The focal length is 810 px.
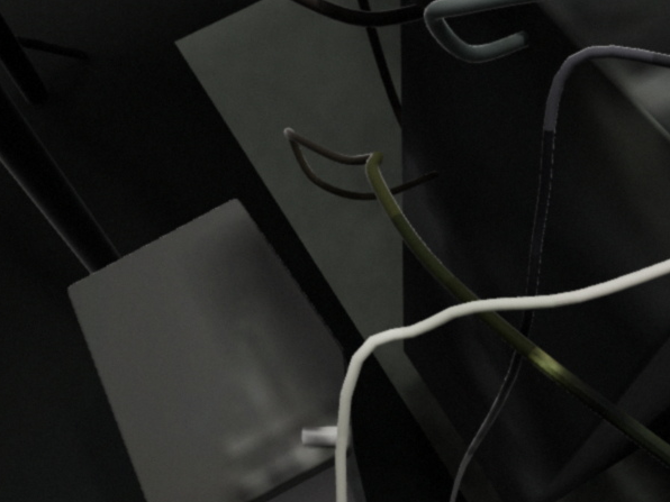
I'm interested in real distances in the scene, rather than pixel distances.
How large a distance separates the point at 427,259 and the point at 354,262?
788 mm

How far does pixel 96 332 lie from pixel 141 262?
0.056 m

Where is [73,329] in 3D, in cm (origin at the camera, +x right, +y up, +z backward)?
(-36.6, -11.0, -112.6)

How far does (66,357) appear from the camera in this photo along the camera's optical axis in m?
1.107

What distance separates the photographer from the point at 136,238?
118.7 cm

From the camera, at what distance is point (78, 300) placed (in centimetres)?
53.5

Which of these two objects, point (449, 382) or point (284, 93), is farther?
point (284, 93)

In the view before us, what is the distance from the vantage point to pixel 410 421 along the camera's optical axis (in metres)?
1.029

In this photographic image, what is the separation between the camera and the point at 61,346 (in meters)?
1.116

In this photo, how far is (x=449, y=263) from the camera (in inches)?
25.02

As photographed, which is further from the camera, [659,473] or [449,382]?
[659,473]

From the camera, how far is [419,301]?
78.4 cm

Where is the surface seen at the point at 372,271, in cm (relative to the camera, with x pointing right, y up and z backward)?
(5.3, -2.8, -112.9)

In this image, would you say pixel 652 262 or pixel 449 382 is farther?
pixel 449 382

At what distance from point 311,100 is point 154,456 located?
87.5 cm

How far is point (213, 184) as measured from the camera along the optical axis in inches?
48.02

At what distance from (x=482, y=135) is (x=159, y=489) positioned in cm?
27.9
